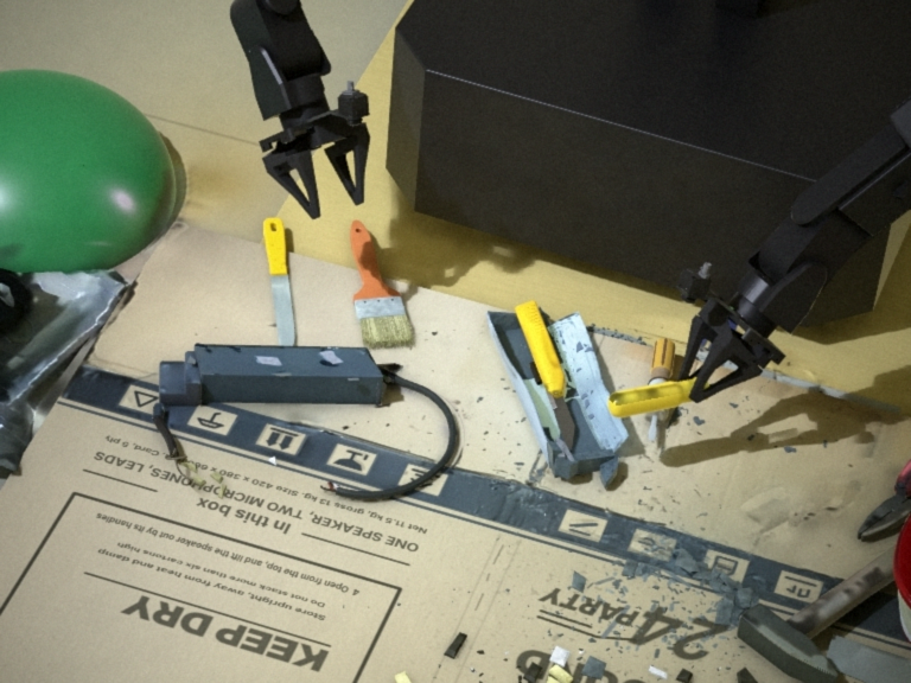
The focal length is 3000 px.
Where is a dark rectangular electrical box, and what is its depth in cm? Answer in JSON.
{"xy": [274, 371], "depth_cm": 327.9}
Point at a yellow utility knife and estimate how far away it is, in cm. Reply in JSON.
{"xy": [530, 312], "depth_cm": 339.8}
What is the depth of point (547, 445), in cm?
323.0
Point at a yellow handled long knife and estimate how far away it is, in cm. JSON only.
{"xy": [276, 259], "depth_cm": 347.0}
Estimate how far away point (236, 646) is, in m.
3.035
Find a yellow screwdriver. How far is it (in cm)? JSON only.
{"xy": [670, 394], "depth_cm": 320.6}
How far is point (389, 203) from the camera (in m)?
3.592
